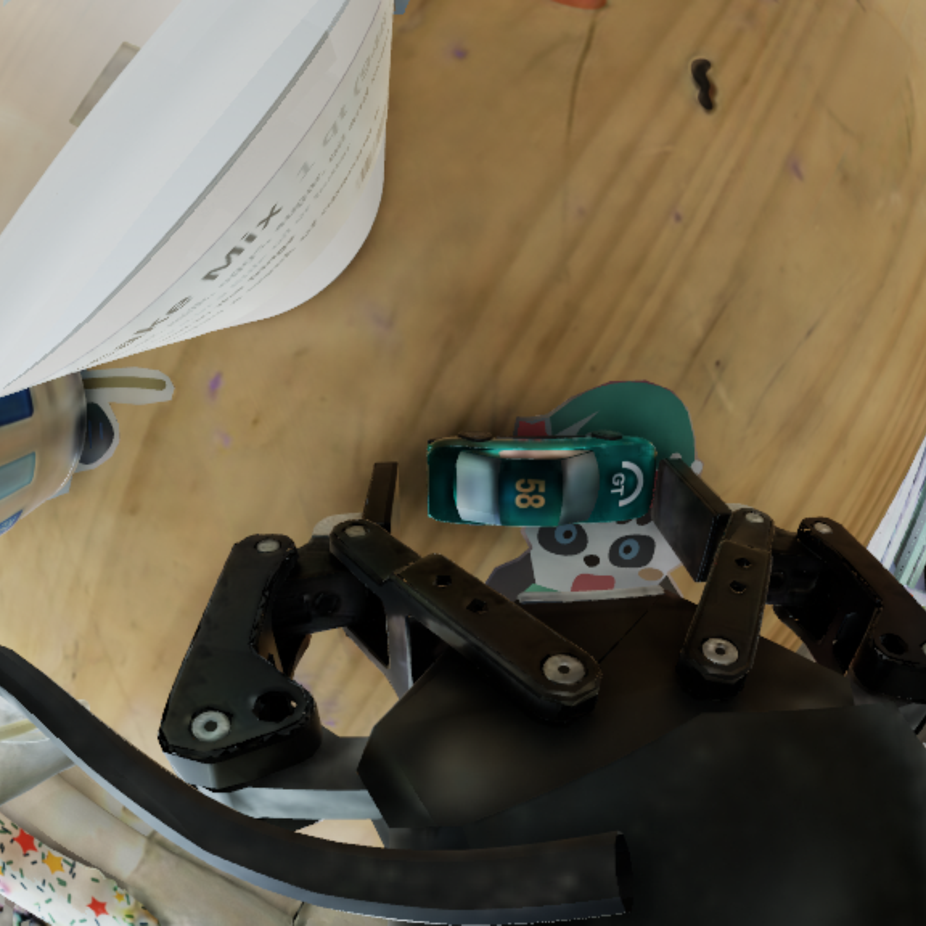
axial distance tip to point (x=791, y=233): 0.9 centimeters.
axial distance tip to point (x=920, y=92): 2.4 centimeters.
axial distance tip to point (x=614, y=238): 0.7 centimeters.
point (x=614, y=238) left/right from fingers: 2.5 centimeters to the right.
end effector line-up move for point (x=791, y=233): 9.3 centimeters to the right / 8.5 centimeters up.
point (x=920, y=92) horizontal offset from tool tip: 18.2 centimeters to the right.
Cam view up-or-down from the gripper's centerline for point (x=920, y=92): Up.
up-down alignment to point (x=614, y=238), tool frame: 7.4 centimeters up.
